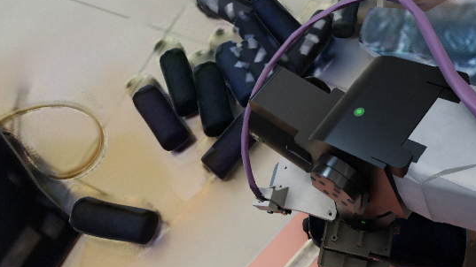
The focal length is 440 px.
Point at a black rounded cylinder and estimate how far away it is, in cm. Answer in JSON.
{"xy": [120, 217], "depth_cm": 82.0}
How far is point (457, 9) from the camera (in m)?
0.714
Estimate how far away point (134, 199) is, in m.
0.891
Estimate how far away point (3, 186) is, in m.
0.836
